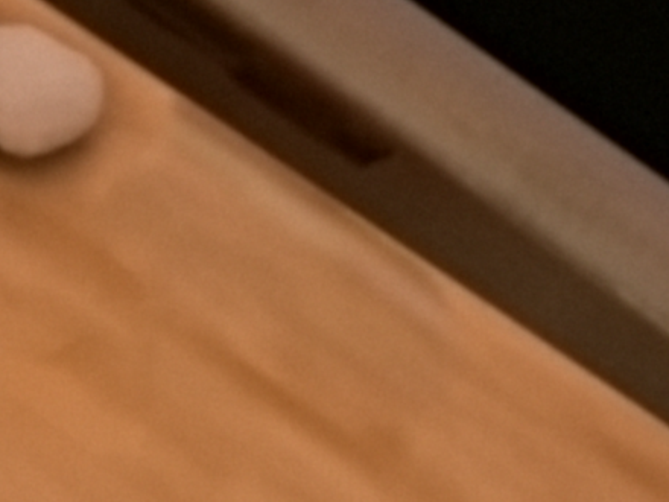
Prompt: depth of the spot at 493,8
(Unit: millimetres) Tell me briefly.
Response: I'd estimate 727 mm.

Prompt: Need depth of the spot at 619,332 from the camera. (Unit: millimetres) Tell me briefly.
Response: Depth: 700 mm.

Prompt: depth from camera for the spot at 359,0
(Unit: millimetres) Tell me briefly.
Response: That's 736 mm.

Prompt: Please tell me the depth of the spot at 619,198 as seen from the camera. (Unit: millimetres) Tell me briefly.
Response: It's about 725 mm away.

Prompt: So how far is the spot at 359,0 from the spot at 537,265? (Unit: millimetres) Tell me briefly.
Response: I get 231 mm.

